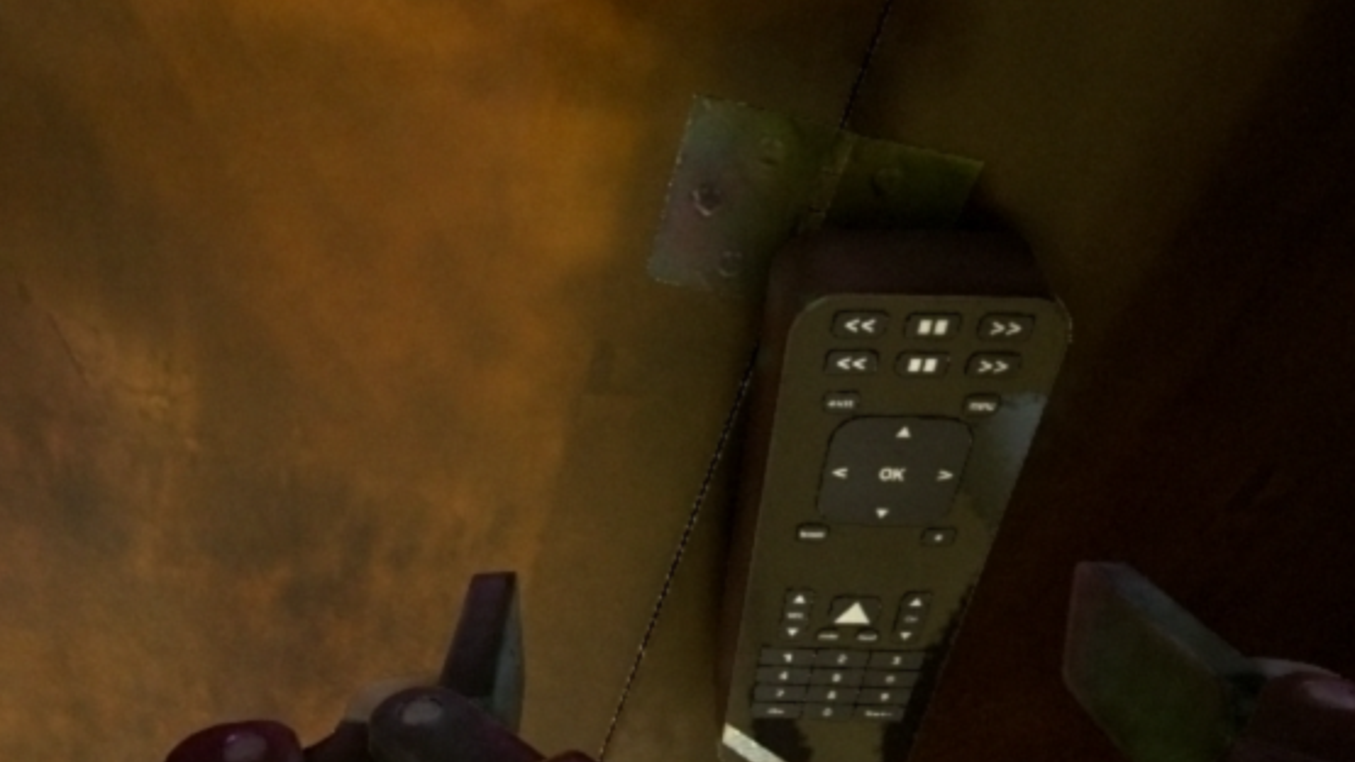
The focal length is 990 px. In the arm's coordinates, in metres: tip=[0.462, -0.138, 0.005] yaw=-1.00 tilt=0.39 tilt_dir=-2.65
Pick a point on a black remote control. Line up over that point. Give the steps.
Black remote control: pixel (853, 653)
Spot straight below the gripper: (738, 333)
Offset right in the picture ~ 0.032 m
Offset up in the picture ~ -0.080 m
Picture right, in the arm's axes = (cos(yaw), sin(yaw)) = (cos(-1.00), sin(-1.00)) = (0.540, -0.841)
Picture up, in the arm's axes = (-sin(yaw), cos(yaw)) = (0.841, 0.540)
Move = offset right * picture right + offset up * picture up = 0.032 * (0.540, -0.841) + (-0.080) * (0.841, 0.540) = (-0.050, -0.070) m
New position = tip + move = (0.462, -0.138) + (-0.050, -0.070) = (0.412, -0.208) m
Distance to move = sqrt((-0.050)**2 + (-0.070)**2) = 0.086 m
Already lined up (within 0.02 m)? 0.086 >= 0.02, so no
